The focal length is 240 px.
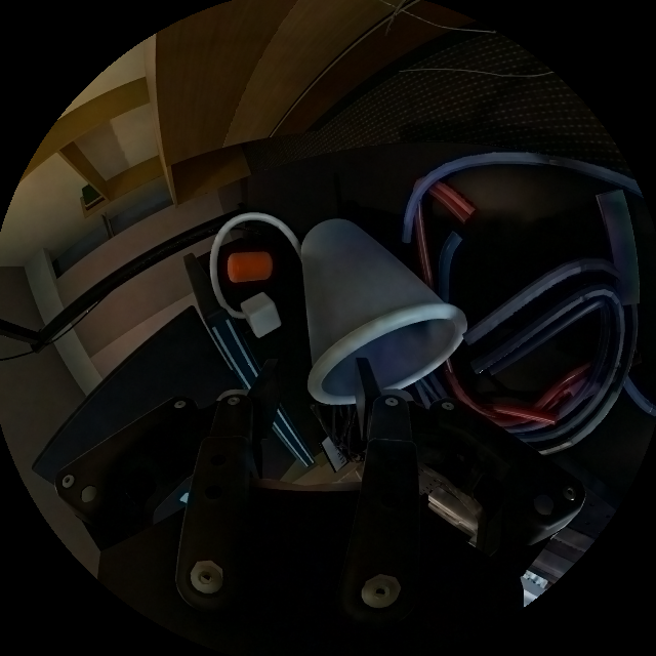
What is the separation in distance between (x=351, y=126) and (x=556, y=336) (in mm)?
1171

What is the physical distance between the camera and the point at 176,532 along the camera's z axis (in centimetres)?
2.7

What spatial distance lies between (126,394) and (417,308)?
0.24 meters

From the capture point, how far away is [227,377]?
0.26m

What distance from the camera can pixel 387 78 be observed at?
0.51m

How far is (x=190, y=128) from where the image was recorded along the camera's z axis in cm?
49.0

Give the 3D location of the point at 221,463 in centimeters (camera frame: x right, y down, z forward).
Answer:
(-2.3, 2.9, 4.1)

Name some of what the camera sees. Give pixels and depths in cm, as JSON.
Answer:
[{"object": "curved flexible tube", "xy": [485, 158], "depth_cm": 6.7}]

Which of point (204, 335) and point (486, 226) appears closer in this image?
point (486, 226)

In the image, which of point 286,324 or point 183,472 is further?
point 286,324

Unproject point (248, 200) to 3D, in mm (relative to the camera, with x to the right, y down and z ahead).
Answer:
(-130, -208, 330)

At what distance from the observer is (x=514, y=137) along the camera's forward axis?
364 mm

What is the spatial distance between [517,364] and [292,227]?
26.0 centimetres

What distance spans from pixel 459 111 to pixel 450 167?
79.8 cm

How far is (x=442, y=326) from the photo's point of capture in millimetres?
122

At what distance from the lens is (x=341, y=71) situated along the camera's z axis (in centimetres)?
43.4

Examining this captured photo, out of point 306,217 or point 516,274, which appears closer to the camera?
point 516,274

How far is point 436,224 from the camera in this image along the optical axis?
11.8 cm
